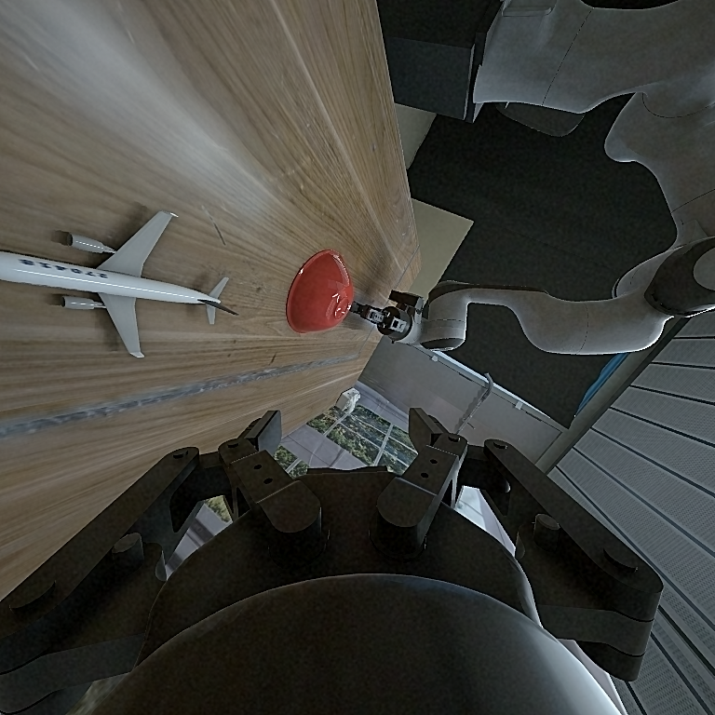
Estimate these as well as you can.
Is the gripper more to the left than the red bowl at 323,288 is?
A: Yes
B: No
B

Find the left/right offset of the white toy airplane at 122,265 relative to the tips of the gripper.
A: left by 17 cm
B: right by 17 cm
A

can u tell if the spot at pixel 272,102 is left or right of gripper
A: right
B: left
B

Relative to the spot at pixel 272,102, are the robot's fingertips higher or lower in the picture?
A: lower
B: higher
A

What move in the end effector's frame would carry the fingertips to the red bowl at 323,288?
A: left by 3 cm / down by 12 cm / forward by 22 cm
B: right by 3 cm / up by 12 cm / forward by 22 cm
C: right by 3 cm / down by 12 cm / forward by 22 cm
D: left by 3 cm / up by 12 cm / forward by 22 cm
D

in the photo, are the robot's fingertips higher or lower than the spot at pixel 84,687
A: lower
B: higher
B

